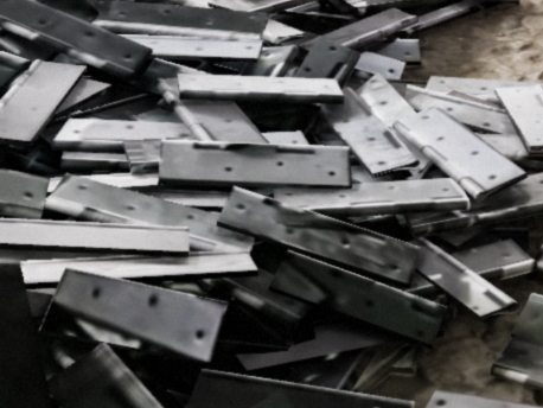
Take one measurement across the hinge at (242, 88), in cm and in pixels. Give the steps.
True span: about 11.8 cm
Edges: (178, 86), (341, 92)
Span in the image = sqrt((341 - 178)^2 + (92 - 86)^2) = 163 px
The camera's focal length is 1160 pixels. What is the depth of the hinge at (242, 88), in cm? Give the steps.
Depth = focal length * true span / span in the image = 1160 * 11.8 / 163 = 84.0 cm
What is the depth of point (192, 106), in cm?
80.4
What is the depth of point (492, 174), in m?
0.751
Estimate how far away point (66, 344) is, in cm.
58.2
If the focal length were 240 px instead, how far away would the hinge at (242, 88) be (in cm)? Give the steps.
Depth = focal length * true span / span in the image = 240 * 11.8 / 163 = 17.4 cm
